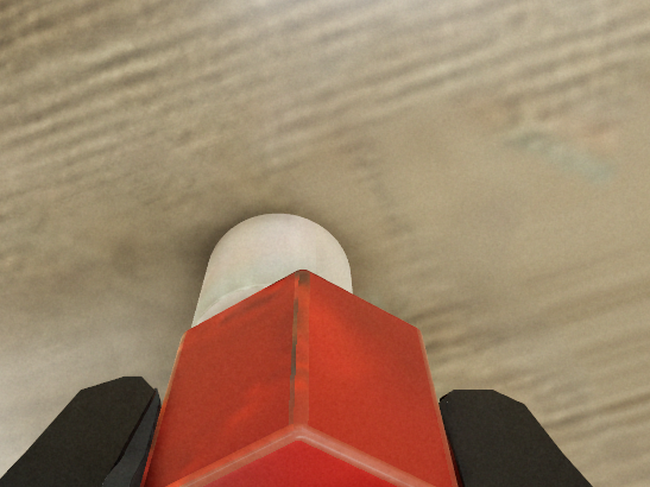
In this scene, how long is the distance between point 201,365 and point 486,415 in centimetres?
4.0

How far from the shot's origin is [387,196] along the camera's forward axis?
0.150m

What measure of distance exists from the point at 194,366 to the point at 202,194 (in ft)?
0.149

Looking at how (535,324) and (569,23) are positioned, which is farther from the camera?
(535,324)

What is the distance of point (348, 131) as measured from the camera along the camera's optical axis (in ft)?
0.473

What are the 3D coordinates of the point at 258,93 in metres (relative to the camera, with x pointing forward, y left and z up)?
(0.141, 0.012, 0.027)

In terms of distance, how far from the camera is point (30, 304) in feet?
0.520

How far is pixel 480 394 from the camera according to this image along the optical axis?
4.45 inches

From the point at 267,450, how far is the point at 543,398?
0.325ft

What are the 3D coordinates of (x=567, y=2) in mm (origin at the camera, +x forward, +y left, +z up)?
(135, -41, 41)

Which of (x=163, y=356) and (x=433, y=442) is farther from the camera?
(x=163, y=356)

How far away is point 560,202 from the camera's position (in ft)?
0.495

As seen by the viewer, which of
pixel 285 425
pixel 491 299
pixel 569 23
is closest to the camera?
pixel 285 425

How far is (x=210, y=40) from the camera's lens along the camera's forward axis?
0.450 ft

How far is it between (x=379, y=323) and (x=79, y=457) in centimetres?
4.7

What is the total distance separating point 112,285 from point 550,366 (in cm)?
9.2

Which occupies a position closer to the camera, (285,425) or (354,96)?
(285,425)

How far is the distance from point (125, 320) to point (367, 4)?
0.079 m

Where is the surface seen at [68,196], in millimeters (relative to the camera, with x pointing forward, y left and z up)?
(149, 49, 9)

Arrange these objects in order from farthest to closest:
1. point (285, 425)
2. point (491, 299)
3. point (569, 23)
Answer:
point (491, 299), point (569, 23), point (285, 425)

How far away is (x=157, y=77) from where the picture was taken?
0.458 feet

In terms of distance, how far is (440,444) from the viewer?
10.0 cm

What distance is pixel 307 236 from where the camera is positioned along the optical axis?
0.143 meters
